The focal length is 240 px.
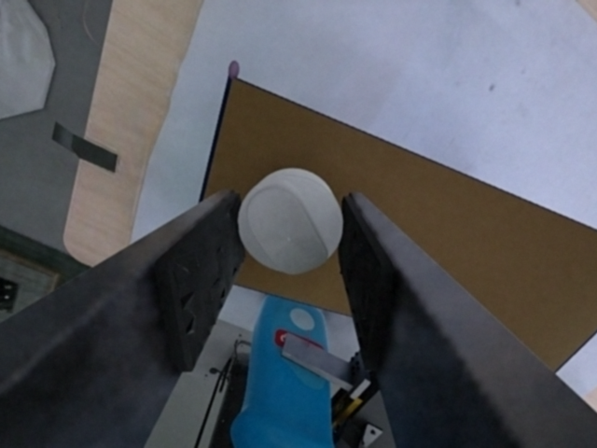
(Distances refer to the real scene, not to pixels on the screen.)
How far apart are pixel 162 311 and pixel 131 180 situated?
307mm

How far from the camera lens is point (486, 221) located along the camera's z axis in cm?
11.1

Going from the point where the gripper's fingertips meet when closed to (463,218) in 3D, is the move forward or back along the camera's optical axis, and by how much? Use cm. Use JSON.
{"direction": "forward", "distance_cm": 2.8}

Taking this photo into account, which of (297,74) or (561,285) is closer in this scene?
(561,285)

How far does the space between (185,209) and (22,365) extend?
29.1 cm

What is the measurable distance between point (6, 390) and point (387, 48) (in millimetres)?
293

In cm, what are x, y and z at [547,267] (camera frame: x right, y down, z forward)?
(13.3, 2.3, 11.9)

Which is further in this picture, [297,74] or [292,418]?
[297,74]

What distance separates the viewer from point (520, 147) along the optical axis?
252 mm

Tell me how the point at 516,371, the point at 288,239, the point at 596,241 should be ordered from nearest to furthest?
the point at 516,371 → the point at 288,239 → the point at 596,241

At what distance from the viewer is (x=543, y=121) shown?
24.2 cm

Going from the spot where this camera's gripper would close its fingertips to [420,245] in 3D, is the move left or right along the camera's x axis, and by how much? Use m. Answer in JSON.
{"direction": "right", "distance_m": 0.063}

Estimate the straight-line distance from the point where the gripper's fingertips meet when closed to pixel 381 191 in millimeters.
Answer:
50

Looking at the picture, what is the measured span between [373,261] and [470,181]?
0.094 metres

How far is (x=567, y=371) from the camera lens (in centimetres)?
37.9

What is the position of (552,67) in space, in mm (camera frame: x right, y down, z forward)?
(256, -157, 224)

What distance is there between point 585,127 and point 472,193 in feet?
0.938

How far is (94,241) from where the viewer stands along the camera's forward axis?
12.64 inches

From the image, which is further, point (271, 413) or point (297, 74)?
point (297, 74)

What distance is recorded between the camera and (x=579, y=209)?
0.275 m

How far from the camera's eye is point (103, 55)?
0.247m

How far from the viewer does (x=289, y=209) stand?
0.206ft

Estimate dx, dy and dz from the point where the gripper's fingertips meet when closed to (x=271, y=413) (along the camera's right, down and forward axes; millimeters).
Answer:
(-17, 139, 100)

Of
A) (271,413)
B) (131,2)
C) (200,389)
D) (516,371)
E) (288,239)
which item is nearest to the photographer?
(516,371)

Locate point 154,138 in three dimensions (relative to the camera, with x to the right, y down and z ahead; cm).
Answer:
(-15.2, -9.2, 27.3)

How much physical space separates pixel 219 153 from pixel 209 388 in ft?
5.378

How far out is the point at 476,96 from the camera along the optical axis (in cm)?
23.6
